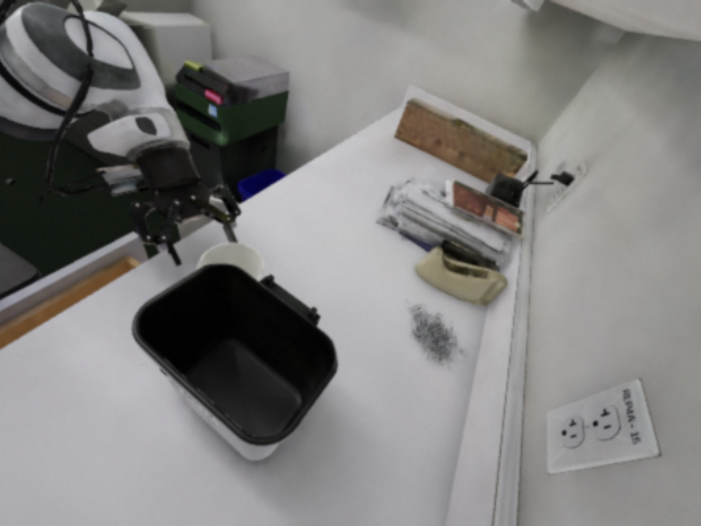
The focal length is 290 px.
the booklet at pixel (507, 213) depth from viewpoint	743 millimeters
camera depth of the long brown block at pixel (468, 158)	1069 millimeters
shallower of the black landfill bin at pixel (268, 355) and the tape dispenser at pixel (488, 292)	The black landfill bin
the spot at pixel (50, 483) observed depth	307 millimeters
farther from lens, the spot at pixel (325, 343) or the spot at pixel (396, 429)	The spot at pixel (396, 429)
the spot at pixel (133, 130) compared to the spot at pixel (479, 38), nearer	The spot at pixel (133, 130)
distance camera to the spot at pixel (643, 57)	697 millimeters
the spot at pixel (546, 510) depth from viewpoint	289 millimeters
